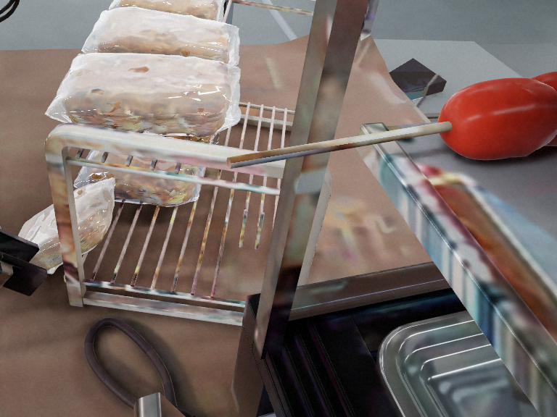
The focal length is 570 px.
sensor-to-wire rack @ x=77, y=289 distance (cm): 46
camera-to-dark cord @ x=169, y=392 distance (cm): 42
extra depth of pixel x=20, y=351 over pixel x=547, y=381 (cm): 28
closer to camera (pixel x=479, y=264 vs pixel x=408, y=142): pixel x=479, y=264
